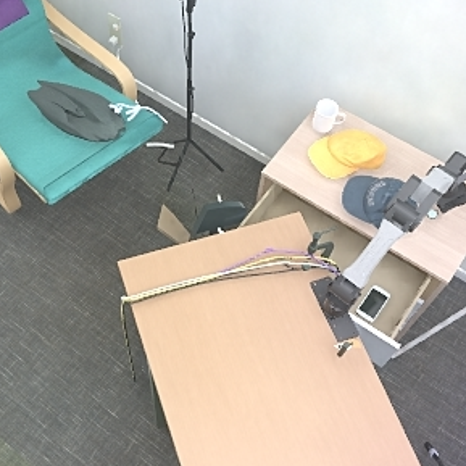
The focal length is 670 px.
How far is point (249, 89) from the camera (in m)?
2.83
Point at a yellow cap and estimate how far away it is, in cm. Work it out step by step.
Location: (331, 158)
Edges: (313, 161), (383, 144)
Apparent size = √((383 − 313)² + (161 − 144)²) = 72 px
Actual size ≈ 23.8 cm
Distance from the camera = focal length × actual size ÷ apparent size = 670 × 23.8 ÷ 72 = 221.5 cm
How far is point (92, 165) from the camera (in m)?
2.53
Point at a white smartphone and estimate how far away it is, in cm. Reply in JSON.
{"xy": [376, 299], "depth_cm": 227.0}
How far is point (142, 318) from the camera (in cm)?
196.0
